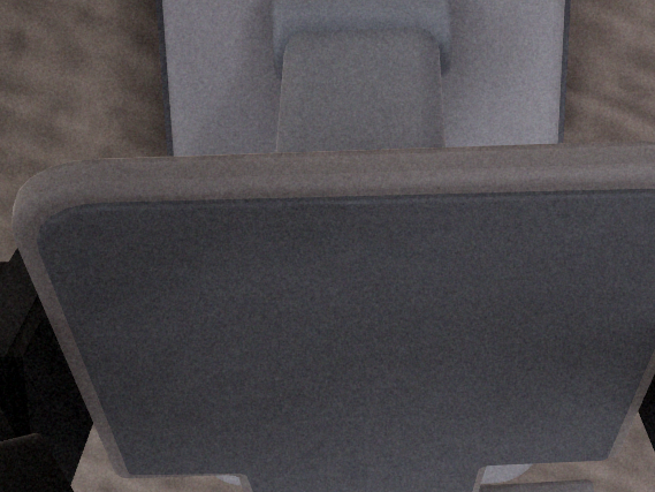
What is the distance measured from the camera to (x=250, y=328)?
129 mm

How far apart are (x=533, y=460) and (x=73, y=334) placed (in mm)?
63

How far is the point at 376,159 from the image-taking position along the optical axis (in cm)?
11.0

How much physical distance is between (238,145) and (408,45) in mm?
39

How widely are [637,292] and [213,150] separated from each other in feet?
0.366

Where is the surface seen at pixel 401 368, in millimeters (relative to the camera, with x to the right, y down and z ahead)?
(8, 13, 138)

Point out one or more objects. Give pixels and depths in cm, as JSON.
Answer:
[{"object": "white phone holder", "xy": [303, 296], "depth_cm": 12.4}]

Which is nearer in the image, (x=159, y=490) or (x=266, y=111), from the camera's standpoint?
(x=266, y=111)

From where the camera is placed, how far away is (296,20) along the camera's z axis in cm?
20.2

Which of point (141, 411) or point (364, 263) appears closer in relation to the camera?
point (364, 263)

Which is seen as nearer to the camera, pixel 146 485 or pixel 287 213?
pixel 287 213

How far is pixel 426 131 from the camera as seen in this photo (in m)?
0.182

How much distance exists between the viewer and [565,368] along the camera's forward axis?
139 millimetres

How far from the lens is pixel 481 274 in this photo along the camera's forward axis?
0.398ft

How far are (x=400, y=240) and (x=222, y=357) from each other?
0.092ft

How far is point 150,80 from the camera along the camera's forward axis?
0.248 m

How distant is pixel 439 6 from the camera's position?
7.95 inches

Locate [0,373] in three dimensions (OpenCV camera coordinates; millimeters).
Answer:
(-30, 12, 120)
